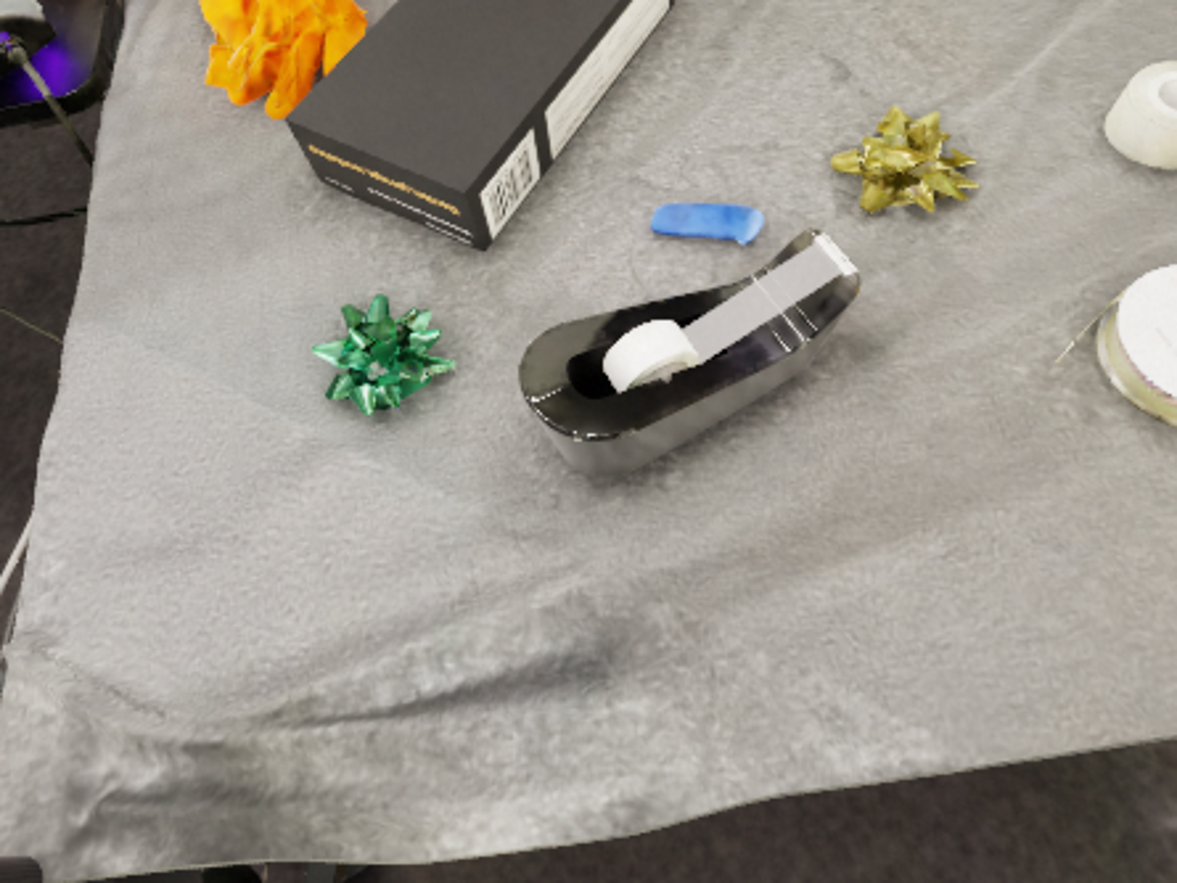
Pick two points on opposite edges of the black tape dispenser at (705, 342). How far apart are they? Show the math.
Real size ≈ 15.6 cm
Edge pixels: (542, 424), (856, 267)
Apparent size = √((856 - 542)² + (424 - 267)²) = 351 px
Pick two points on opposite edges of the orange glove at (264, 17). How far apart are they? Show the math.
Real size ≈ 11.9 cm
Edge pixels: (203, 13), (365, 26)
Apparent size = √((365 - 203)² + (26 - 13)²) = 163 px
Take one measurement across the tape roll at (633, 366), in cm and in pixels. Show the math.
Real size ≈ 3.8 cm
Edge pixels: (611, 378), (684, 335)
Apparent size = √((684 - 611)² + (378 - 335)²) = 85 px
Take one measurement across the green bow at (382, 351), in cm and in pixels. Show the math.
Real size ≈ 6.1 cm
Edge pixels: (336, 367), (441, 332)
Apparent size = √((441 - 336)² + (367 - 332)²) = 111 px
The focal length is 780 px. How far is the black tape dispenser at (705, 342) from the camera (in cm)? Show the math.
Distance from the camera = focal length · real size / apparent size = 780 · 15.6 / 351 = 34.7 cm
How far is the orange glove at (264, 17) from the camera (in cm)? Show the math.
Distance from the camera = focal length · real size / apparent size = 780 · 11.9 / 163 = 56.9 cm
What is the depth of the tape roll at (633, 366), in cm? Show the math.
Distance from the camera = focal length · real size / apparent size = 780 · 3.8 / 85 = 34.9 cm
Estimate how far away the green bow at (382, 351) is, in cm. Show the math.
Distance from the camera = focal length · real size / apparent size = 780 · 6.1 / 111 = 42.9 cm
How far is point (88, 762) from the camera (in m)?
0.353
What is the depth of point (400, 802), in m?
0.325
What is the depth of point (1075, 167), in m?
0.437
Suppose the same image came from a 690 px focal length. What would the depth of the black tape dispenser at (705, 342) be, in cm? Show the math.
Distance from the camera = focal length · real size / apparent size = 690 · 15.6 / 351 = 30.7 cm
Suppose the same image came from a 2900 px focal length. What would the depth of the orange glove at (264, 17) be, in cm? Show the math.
Distance from the camera = focal length · real size / apparent size = 2900 · 11.9 / 163 = 211.7 cm
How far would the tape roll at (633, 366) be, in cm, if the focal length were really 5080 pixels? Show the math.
Distance from the camera = focal length · real size / apparent size = 5080 · 3.8 / 85 = 227.1 cm
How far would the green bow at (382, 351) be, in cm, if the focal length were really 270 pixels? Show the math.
Distance from the camera = focal length · real size / apparent size = 270 · 6.1 / 111 = 14.8 cm
